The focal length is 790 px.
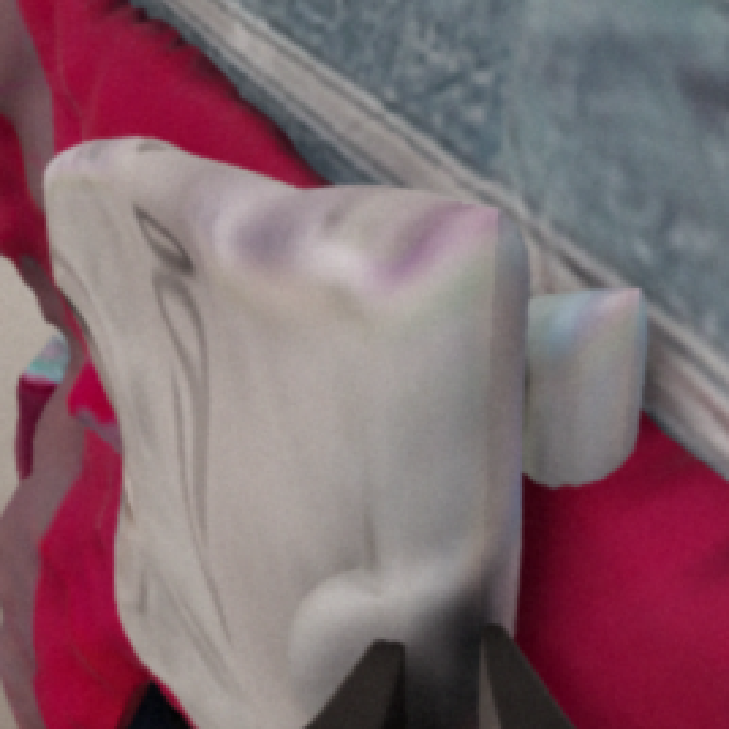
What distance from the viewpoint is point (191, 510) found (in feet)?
0.632

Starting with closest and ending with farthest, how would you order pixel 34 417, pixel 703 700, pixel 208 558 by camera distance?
pixel 703 700 → pixel 208 558 → pixel 34 417

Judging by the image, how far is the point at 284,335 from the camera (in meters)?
0.114

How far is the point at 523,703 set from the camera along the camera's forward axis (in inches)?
3.09

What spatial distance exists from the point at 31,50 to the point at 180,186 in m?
0.276

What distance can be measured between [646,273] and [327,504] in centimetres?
6.5

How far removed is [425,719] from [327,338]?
0.055 meters

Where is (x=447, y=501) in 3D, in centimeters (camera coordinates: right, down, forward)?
(1.0, 1.7, 9.6)

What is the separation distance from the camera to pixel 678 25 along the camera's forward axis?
0.108 m

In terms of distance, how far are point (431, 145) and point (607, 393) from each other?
76mm

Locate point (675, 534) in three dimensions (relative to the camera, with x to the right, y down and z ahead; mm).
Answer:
(48, 26, 114)

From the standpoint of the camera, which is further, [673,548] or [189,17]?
[189,17]

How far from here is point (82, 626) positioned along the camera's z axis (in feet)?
1.549

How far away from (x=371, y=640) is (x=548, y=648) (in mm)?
34

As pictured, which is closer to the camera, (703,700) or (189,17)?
(703,700)

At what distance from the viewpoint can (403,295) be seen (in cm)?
9.1

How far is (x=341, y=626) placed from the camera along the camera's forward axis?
101mm

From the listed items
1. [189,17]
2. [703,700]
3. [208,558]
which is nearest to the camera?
[703,700]

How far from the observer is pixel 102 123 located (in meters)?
0.285

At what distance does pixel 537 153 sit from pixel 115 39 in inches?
8.68

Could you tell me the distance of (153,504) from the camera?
0.300 meters

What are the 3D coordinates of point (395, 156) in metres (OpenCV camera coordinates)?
(0.007, -0.049, 0.181)
